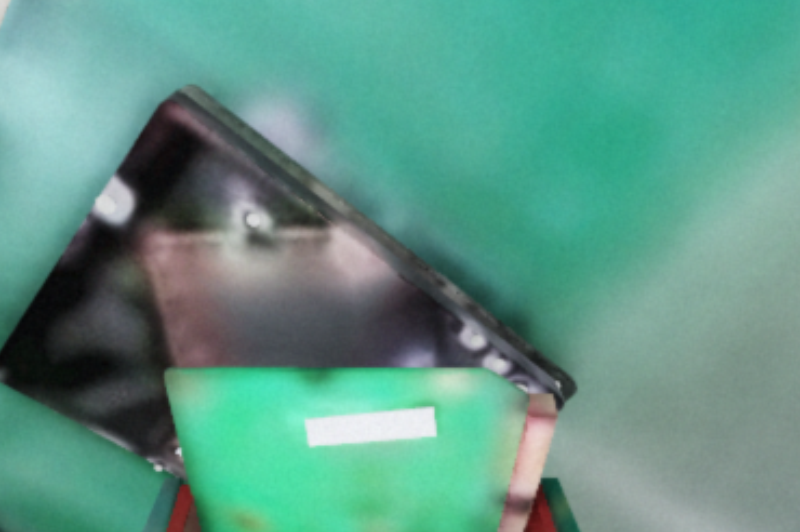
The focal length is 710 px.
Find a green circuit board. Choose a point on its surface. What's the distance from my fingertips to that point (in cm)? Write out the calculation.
Where the fingertips would meet: pixel (361, 520), depth ≈ 14.7 cm
Green circuit board: pixel (444, 457), depth ≈ 12.9 cm
Ahead = object depth − fingertip depth = 12.9 − 14.7 = -1.8 cm
Right of the fingertips ≈ 1.5 cm
Down from the fingertips ≈ -1.5 cm
Total distance = √(ahead² + right² + down²) = √((-1.8)² + 1.5² + (-1.5)²) = 2.8 cm
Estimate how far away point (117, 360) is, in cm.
19.9
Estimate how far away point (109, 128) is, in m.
0.179
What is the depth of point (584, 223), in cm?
19.3
